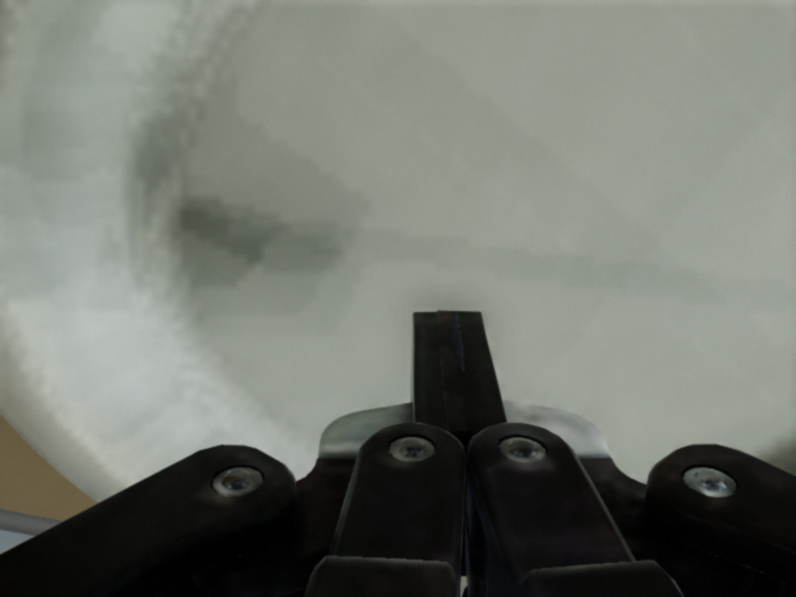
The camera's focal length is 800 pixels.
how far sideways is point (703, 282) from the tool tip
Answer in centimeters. right by 4.9
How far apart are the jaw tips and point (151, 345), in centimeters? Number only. 5.8
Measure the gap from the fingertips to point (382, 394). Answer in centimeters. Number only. 3.9
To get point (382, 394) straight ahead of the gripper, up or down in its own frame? down
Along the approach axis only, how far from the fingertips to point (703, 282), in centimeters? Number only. 2.0
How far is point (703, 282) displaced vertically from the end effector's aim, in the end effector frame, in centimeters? up by 0.7
